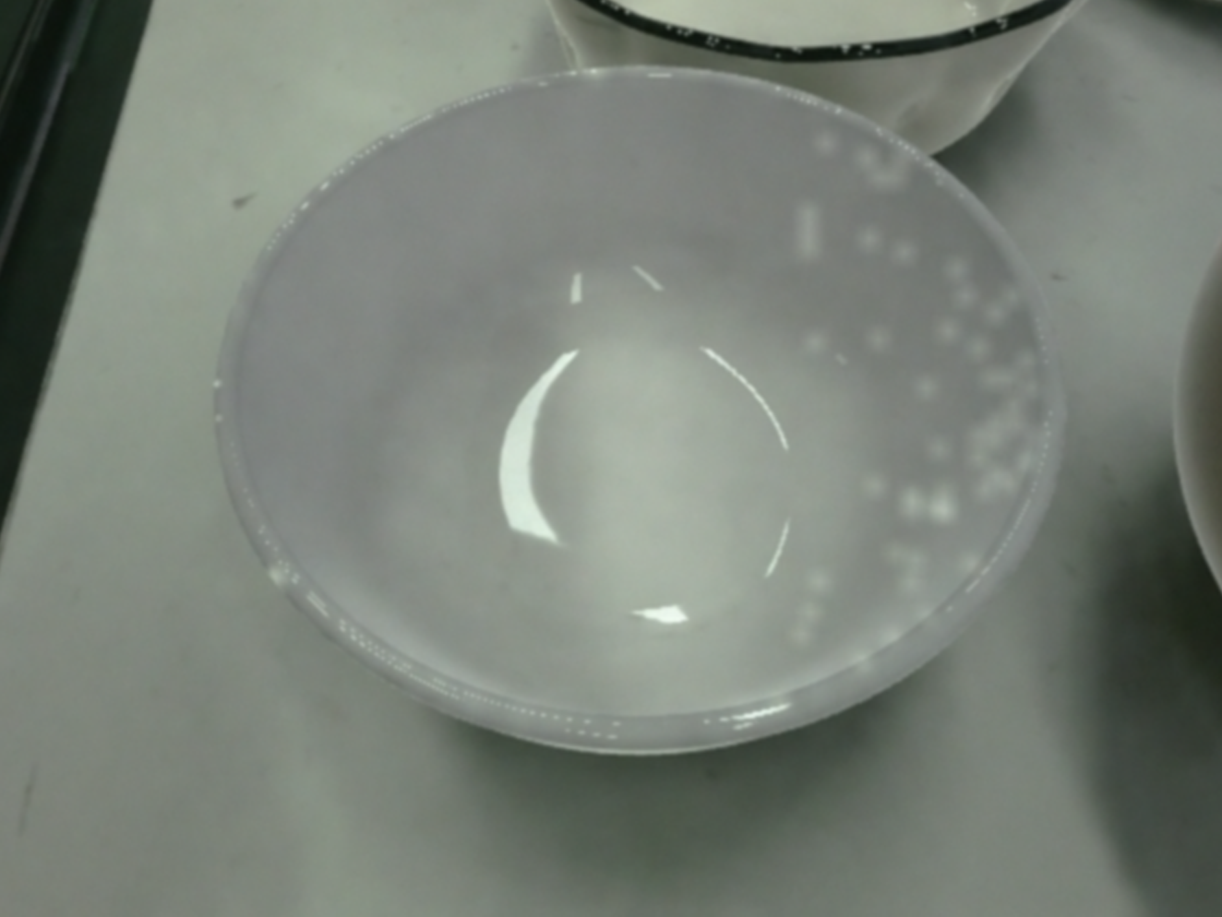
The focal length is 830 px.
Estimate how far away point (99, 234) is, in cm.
20.5
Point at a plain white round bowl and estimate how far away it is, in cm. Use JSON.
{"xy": [764, 335], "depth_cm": 15.9}
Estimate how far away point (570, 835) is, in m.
0.125
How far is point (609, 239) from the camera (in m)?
0.164
